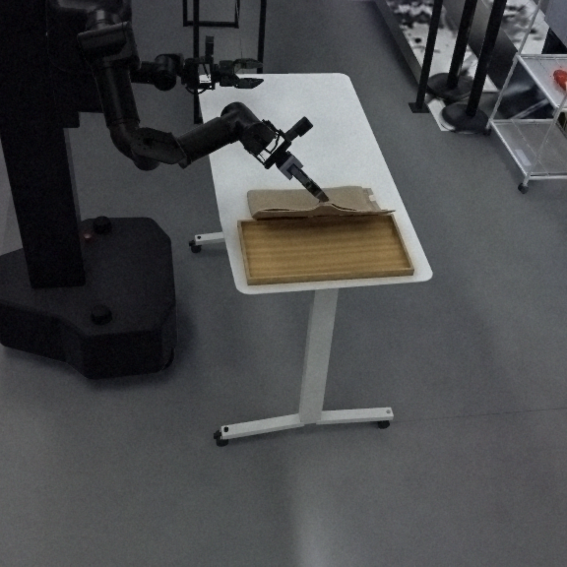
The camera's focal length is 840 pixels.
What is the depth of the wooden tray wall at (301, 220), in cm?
259.3
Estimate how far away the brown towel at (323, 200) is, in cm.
268.5
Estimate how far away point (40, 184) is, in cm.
257.2
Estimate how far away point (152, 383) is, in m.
3.011
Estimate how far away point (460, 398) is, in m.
3.150
